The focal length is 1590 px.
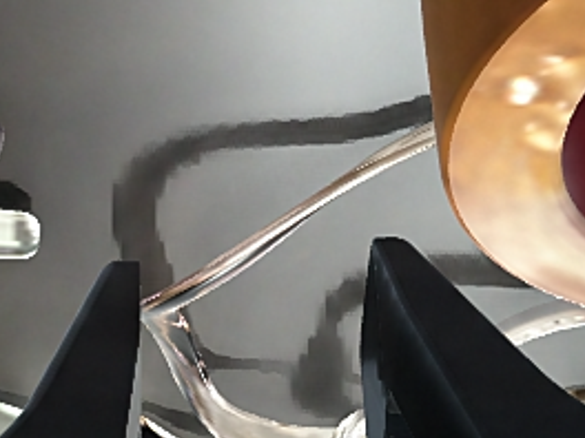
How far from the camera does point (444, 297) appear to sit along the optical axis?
0.129m

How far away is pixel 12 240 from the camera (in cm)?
26.5

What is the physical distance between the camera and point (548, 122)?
17.7 cm

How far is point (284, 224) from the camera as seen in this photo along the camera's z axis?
0.828 feet

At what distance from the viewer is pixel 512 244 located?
0.201m

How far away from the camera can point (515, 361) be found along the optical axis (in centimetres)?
11.7

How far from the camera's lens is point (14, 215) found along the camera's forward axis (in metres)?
0.268

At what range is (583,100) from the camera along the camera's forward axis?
21.2 cm

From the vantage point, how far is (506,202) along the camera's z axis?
7.55 inches
